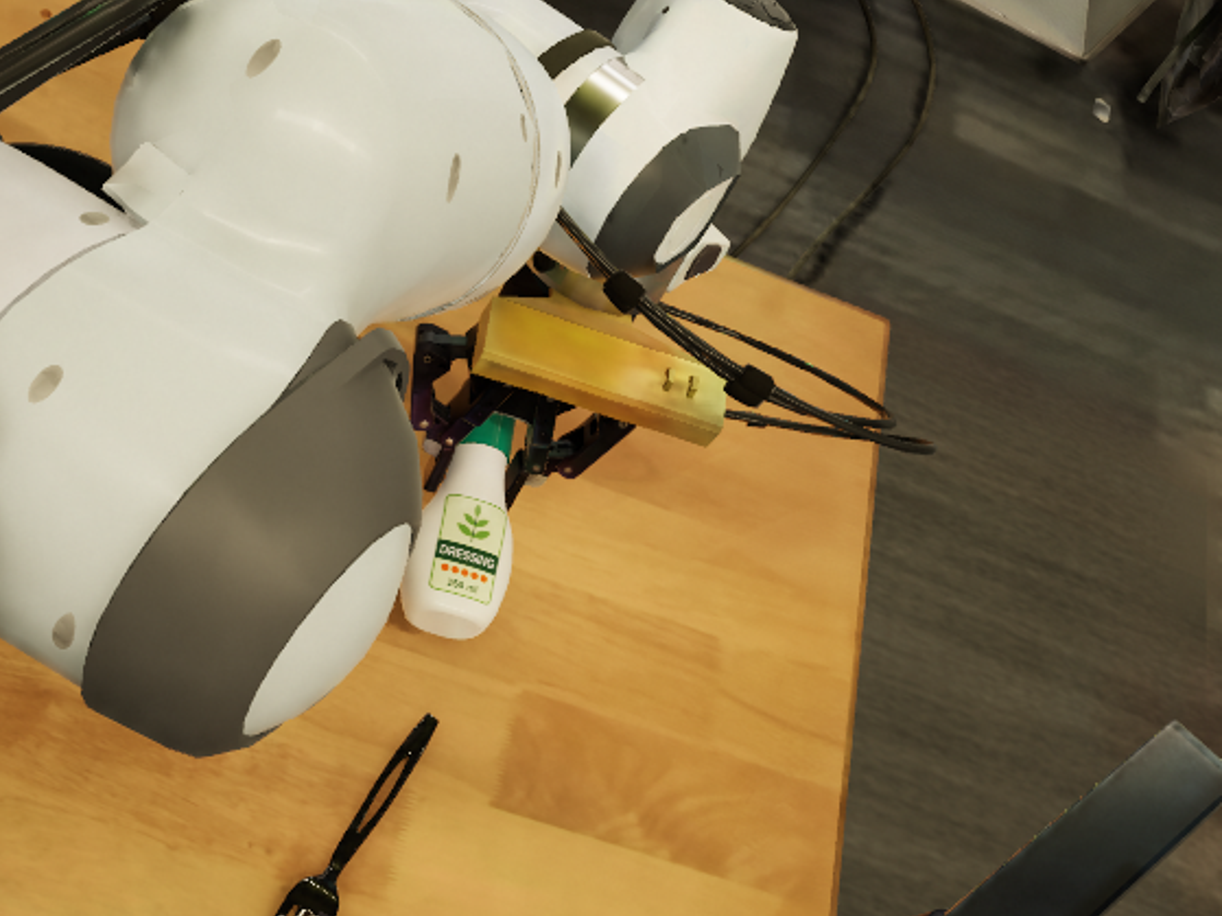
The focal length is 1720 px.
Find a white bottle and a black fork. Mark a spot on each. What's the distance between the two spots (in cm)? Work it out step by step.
White bottle: at (444, 604), depth ~ 95.6 cm
Black fork: at (326, 906), depth ~ 93.6 cm
Difference across the image ~ 17.4 cm
Depth difference = 95.6 - 93.6 = 2.0 cm
Distance = sqrt(difference across the image**2 + depth difference**2) = sqrt(17.4**2 + 2.0**2) = 17.5 cm
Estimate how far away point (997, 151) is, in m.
2.528
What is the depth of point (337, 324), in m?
0.452
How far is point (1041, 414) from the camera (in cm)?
233.0
